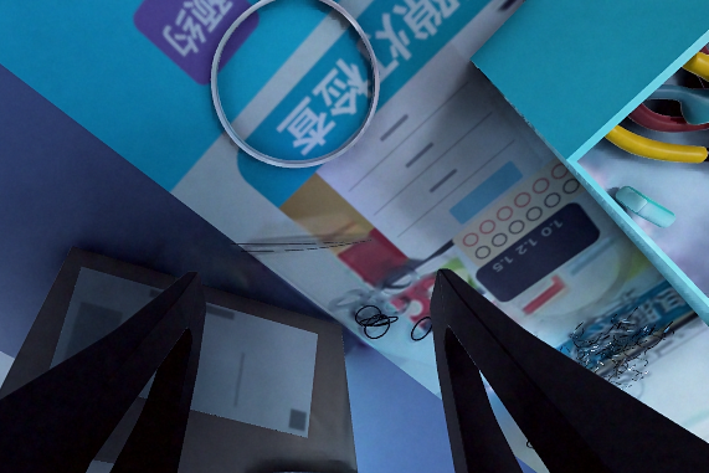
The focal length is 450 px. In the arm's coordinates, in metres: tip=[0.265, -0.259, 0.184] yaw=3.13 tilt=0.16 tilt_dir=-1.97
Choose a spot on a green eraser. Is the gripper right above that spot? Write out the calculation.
Green eraser: pixel (635, 199)
Spot straight below the gripper: (302, 131)
Error right in the image ≈ 0.182 m
Error up in the image ≈ -0.032 m
Image right, in the arm's axes = (cos(yaw), sin(yaw)) = (cos(3.13), sin(3.13)) = (-1.000, 0.012)
Image up, in the arm's axes = (-sin(yaw), cos(yaw)) = (-0.012, -1.000)
Move = error right * image right + error up * image up = 0.182 * (-1.000, 0.012) + (-0.032) * (-0.012, -1.000) = (-0.182, 0.034) m
New position = tip + move = (0.265, -0.259) + (-0.182, 0.034) = (0.083, -0.225) m
Length of the move = sqrt((-0.182)^2 + 0.034^2) = 0.185 m
Lined up (within 0.02 m)? 0.185 >= 0.02, so no
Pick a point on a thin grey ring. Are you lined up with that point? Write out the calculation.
Thin grey ring: pixel (343, 148)
Spot straight below the gripper: (302, 131)
Error right in the image ≈ 0.022 m
Error up in the image ≈ -0.008 m
Image right, in the arm's axes = (cos(yaw), sin(yaw)) = (cos(3.13), sin(3.13)) = (-1.000, 0.012)
Image up, in the arm's axes = (-sin(yaw), cos(yaw)) = (-0.012, -1.000)
Move = error right * image right + error up * image up = 0.022 * (-1.000, 0.012) + (-0.008) * (-0.012, -1.000) = (-0.022, 0.008) m
New position = tip + move = (0.265, -0.259) + (-0.022, 0.008) = (0.243, -0.251) m
Length of the move = sqrt((-0.022)^2 + 0.008^2) = 0.023 m
Lined up (within 0.02 m)? 0.023 >= 0.02, so no
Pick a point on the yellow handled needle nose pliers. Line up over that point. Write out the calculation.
Yellow handled needle nose pliers: pixel (636, 148)
Spot straight below the gripper: (302, 131)
Error right in the image ≈ 0.177 m
Error up in the image ≈ -0.006 m
Image right, in the arm's axes = (cos(yaw), sin(yaw)) = (cos(3.13), sin(3.13)) = (-1.000, 0.012)
Image up, in the arm's axes = (-sin(yaw), cos(yaw)) = (-0.012, -1.000)
Move = error right * image right + error up * image up = 0.177 * (-1.000, 0.012) + (-0.006) * (-0.012, -1.000) = (-0.177, 0.008) m
New position = tip + move = (0.265, -0.259) + (-0.177, 0.008) = (0.088, -0.251) m
Length of the move = sqrt((-0.177)^2 + 0.008^2) = 0.177 m
Lined up to begin with (within 0.02 m)? 0.177 >= 0.02, so no
